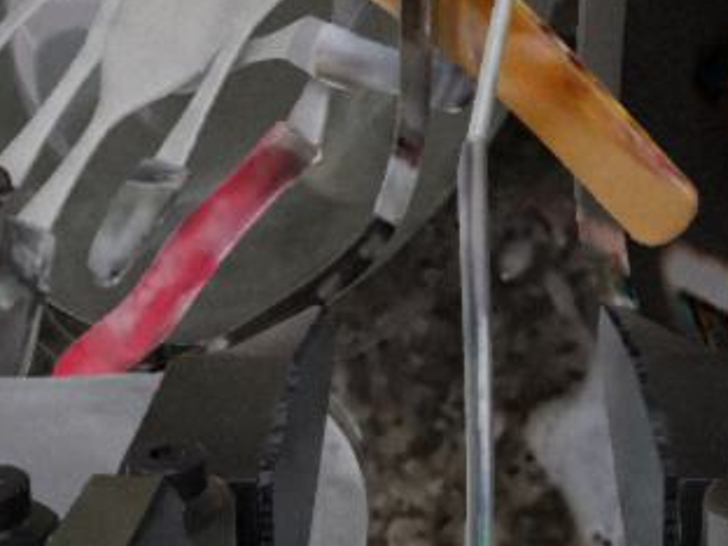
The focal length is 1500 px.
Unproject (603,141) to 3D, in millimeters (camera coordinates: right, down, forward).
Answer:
(51, -28, 314)

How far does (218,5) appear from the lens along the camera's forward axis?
0.422 m

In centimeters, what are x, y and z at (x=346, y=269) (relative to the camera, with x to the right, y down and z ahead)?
(-0.4, -0.1, 34.9)

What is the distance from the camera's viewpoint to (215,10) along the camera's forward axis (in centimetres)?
42.1

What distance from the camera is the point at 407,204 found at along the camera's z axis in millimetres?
338

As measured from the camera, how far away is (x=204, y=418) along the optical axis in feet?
0.445

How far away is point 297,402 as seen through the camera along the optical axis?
0.143m

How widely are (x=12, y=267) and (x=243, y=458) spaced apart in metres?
0.301

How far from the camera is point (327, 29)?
37.7 cm

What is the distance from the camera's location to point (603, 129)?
31.4cm

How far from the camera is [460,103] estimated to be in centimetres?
33.8

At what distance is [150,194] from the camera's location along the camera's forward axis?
1.316ft

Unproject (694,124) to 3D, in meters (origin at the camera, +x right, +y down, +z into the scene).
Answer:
(0.090, -0.040, 0.400)

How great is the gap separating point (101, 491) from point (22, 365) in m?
0.314
